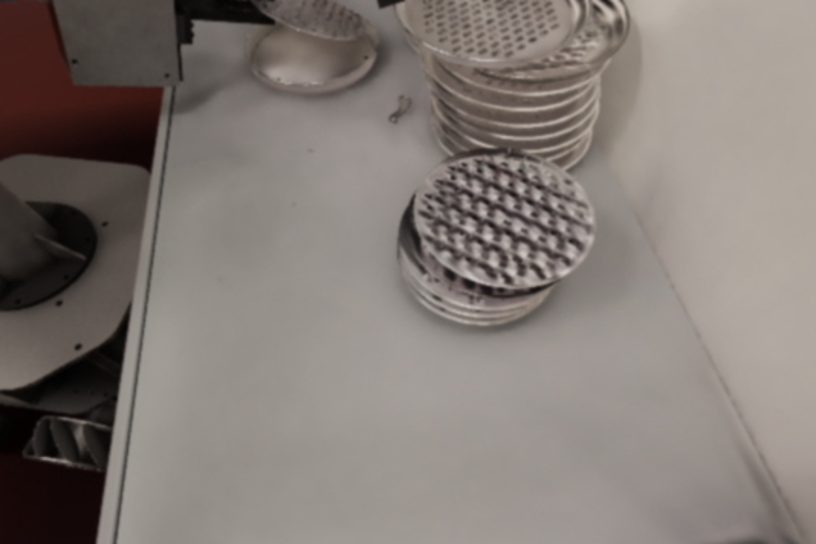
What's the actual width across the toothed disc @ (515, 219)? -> ~0.119 metres
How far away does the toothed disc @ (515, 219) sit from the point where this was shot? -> ~0.279 metres
